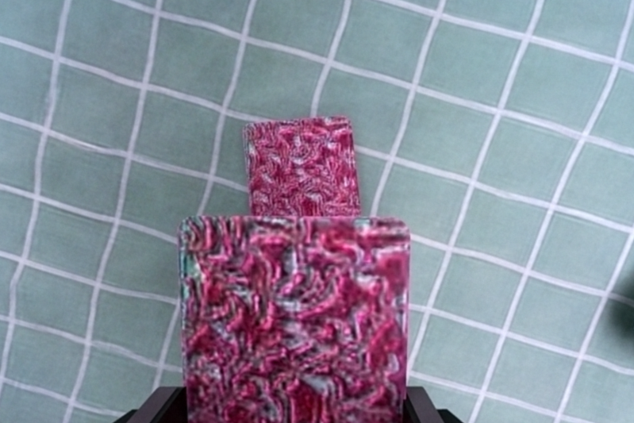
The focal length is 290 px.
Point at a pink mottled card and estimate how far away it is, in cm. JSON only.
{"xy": [266, 333], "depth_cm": 7.2}
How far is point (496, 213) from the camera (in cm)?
16.0
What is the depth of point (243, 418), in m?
0.075
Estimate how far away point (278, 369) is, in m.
0.073
